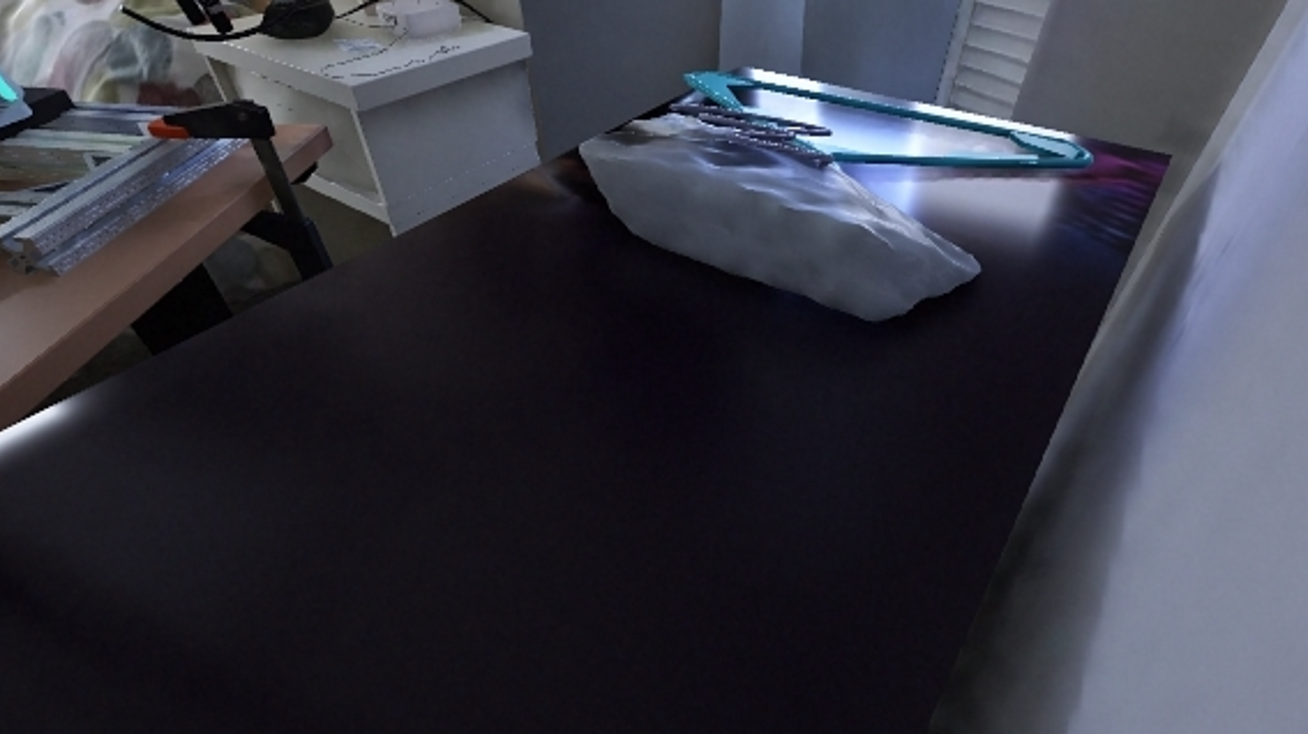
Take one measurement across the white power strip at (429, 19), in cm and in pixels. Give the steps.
True span ≈ 12.9 cm
Edge pixels: (381, 19), (460, 19)
Apparent span = 460 - 381 = 79 px
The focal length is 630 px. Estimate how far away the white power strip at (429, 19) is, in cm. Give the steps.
Depth = focal length × true span / apparent span = 630 × 12.9 / 79 = 102.9 cm
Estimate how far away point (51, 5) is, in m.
1.316
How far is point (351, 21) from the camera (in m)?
1.136
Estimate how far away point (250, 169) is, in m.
0.648
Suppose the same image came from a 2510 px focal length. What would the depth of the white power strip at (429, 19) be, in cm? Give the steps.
Depth = focal length × true span / apparent span = 2510 × 12.9 / 79 = 409.9 cm
